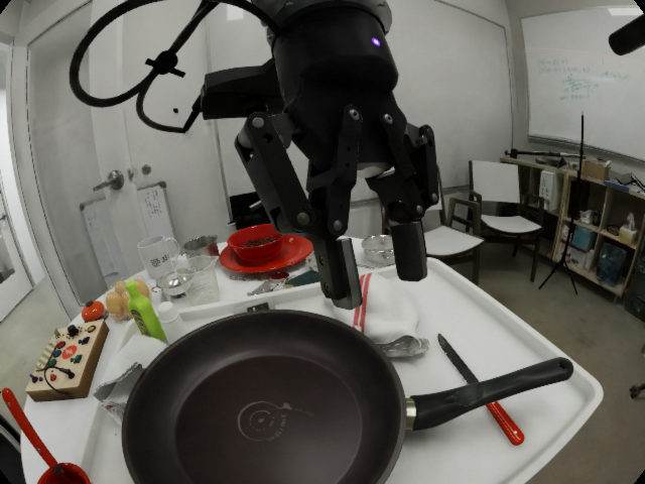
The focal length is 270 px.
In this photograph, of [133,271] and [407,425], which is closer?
[407,425]

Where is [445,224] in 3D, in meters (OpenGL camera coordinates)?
(0.813, 0.116, -1.663)

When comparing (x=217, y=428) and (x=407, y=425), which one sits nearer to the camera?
(x=407, y=425)

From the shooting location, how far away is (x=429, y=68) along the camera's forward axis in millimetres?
1524

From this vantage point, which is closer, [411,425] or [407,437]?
[411,425]

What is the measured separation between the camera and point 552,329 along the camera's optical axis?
1.134 m

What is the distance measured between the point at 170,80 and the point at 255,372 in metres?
1.509

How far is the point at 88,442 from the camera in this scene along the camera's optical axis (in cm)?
18.2

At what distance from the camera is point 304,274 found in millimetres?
574

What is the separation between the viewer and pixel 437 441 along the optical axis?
21.9 centimetres

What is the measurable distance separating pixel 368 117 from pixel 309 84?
4.0 cm

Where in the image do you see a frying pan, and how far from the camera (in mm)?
(230, 406), 283 mm

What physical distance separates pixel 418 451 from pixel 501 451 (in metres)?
0.095

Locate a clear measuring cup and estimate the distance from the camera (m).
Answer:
(191, 277), 0.462 m

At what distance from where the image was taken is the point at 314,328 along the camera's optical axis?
367 mm

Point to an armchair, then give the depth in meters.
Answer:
(517, 225), 1.564 meters

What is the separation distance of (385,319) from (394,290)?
7.2 centimetres

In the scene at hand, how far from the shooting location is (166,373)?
29.4 cm

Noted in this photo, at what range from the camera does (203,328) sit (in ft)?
1.152

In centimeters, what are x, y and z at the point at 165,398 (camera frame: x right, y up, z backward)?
(-20.4, -20.4, -27.2)
